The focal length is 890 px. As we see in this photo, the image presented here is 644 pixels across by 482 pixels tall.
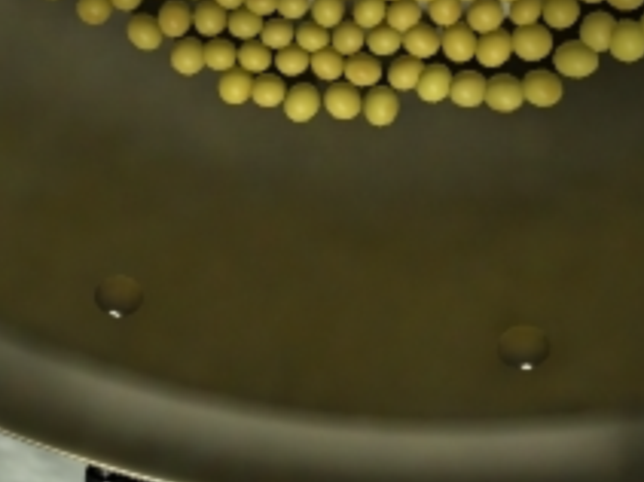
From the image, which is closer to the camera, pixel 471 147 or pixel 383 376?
pixel 383 376

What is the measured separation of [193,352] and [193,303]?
0.035 feet

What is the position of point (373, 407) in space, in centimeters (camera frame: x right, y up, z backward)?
(0.8, -2.7, -14.5)

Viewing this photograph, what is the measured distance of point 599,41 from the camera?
0.160m

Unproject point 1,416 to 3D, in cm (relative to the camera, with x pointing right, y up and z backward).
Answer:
(-5.2, -2.8, -14.1)

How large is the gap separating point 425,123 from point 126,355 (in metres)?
0.073

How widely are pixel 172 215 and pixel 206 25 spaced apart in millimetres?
38

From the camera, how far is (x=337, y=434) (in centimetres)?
14.4

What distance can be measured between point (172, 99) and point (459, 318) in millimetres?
72

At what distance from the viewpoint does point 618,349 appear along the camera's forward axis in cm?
14.2

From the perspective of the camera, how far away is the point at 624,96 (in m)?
0.164

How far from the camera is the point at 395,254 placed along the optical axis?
0.167 meters

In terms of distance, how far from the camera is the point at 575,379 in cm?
14.1

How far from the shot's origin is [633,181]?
16.0cm

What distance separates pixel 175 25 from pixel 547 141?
0.244ft

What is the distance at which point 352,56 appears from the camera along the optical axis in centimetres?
17.2

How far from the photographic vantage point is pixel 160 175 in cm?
17.3

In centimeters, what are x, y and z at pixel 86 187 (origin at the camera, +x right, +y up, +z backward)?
(-4.5, 1.0, -16.7)

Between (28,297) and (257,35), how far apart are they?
69mm
